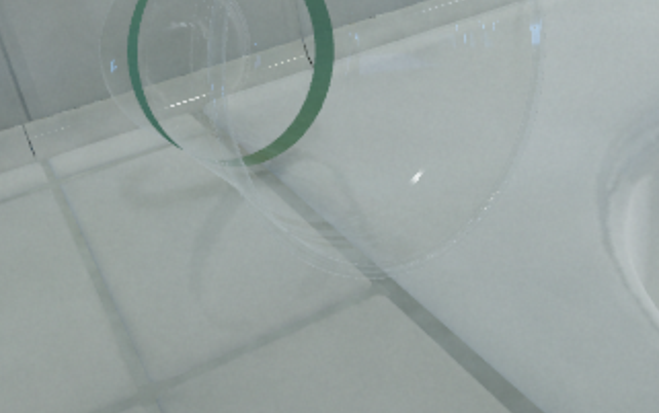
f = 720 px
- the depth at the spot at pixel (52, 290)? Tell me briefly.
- About 178 millimetres.
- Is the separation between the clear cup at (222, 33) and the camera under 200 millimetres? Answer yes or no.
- Yes.
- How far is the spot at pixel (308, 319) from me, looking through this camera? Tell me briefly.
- Roughly 157 millimetres.
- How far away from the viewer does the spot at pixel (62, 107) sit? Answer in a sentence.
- The depth is 252 millimetres.
